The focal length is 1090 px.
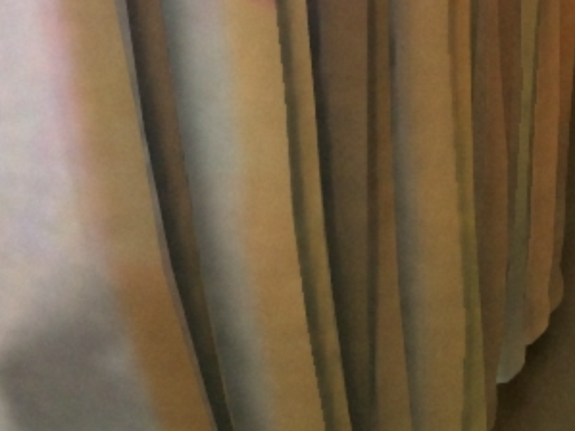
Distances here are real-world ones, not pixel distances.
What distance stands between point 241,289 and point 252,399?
1.5 centimetres

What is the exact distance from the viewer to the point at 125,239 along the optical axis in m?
0.12

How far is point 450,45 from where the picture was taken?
140mm

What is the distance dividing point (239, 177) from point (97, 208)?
0.02 m

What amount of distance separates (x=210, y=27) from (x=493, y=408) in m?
0.11

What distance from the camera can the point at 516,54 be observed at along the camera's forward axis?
188 mm

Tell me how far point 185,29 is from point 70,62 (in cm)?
1.4

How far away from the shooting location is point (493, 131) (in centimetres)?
17.4

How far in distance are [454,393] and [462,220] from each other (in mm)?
25

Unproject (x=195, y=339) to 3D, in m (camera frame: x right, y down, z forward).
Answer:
(-0.011, 0.014, 0.128)

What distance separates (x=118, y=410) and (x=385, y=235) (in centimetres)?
4.0

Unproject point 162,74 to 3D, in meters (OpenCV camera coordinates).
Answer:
(-0.013, -0.015, 0.117)

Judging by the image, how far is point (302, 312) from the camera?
126 mm

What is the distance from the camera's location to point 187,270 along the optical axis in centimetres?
12.5

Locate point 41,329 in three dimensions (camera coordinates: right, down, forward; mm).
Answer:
(-29, 13, 129)

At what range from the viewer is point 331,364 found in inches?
5.33

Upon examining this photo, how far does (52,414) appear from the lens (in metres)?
0.14

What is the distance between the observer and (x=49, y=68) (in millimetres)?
109
